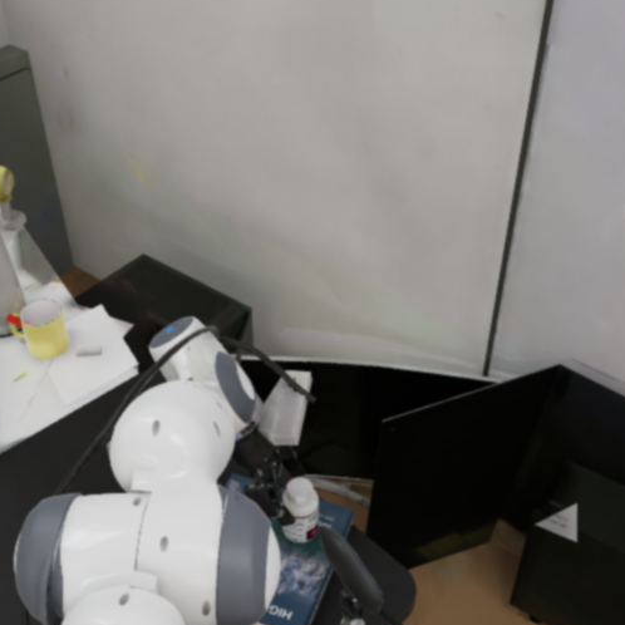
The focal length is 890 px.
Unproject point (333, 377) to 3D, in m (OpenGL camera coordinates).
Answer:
(0.048, -0.153, -2.107)

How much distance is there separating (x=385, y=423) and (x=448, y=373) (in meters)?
0.309

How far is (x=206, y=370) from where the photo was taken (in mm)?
1096

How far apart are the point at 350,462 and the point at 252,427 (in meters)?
1.136

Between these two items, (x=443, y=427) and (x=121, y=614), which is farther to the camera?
(x=443, y=427)

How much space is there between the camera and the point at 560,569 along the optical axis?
188.4 cm

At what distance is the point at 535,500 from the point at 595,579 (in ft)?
0.968

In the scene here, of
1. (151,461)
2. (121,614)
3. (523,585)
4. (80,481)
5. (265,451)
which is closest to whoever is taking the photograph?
(121,614)

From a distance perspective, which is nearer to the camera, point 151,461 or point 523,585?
point 151,461

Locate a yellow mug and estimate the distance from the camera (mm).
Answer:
(49,338), 1734 mm

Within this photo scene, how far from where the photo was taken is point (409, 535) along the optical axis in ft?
6.864

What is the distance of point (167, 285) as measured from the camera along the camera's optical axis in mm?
2235

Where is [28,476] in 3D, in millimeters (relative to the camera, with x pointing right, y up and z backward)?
(-488, -281, -1510)

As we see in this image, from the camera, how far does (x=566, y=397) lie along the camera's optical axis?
1.929 meters

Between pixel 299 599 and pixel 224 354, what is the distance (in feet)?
1.304

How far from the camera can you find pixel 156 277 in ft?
7.410

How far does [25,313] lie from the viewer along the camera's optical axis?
1.758 m

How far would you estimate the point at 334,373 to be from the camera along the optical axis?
2099 mm
